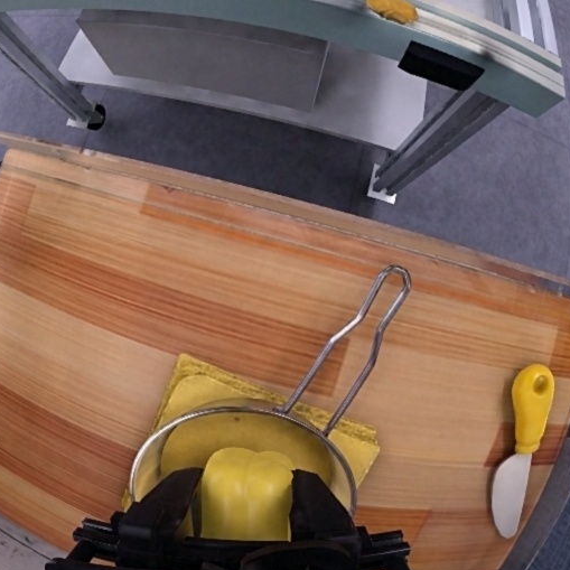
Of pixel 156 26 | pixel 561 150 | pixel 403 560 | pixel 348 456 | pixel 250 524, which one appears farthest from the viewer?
pixel 561 150

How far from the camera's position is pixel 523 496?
6.92 inches

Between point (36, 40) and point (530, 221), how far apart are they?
1.383 m

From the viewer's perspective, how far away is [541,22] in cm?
18.5

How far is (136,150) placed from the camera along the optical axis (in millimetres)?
693

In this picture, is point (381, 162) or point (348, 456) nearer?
point (348, 456)

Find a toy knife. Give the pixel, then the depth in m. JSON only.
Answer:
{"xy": [531, 412], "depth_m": 0.165}

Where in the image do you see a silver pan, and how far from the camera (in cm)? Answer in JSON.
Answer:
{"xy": [151, 461], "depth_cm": 15.8}

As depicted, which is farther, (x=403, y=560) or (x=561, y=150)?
(x=561, y=150)

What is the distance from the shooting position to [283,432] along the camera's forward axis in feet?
0.556

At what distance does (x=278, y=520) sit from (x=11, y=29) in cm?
60.6

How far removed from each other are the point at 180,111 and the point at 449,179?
23.85 inches

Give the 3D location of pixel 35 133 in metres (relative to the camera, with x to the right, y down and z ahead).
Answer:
(-0.606, -0.345, 0.681)

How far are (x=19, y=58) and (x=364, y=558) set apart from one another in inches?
25.03

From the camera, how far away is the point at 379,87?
51.9 cm

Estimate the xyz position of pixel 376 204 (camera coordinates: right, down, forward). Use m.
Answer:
(0.188, -0.160, 0.713)

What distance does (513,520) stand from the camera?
0.178m

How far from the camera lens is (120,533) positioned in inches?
3.10

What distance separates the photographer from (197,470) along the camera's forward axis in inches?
5.01
